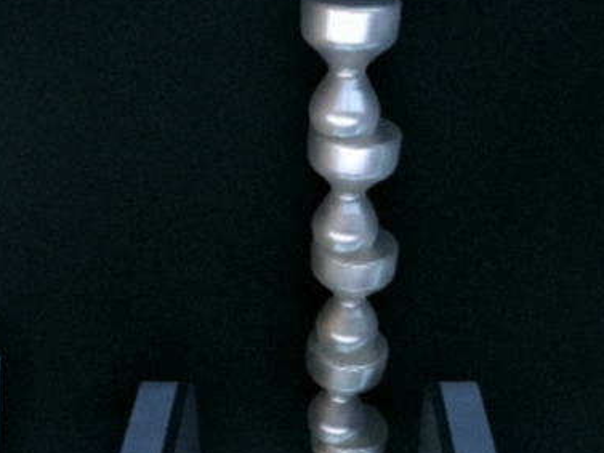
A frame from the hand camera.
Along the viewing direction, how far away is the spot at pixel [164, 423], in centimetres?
11.4 centimetres

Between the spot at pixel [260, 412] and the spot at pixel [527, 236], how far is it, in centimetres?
4.6 centimetres

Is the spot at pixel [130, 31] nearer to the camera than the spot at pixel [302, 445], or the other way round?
The spot at pixel [130, 31]

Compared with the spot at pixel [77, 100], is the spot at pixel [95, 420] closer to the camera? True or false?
False

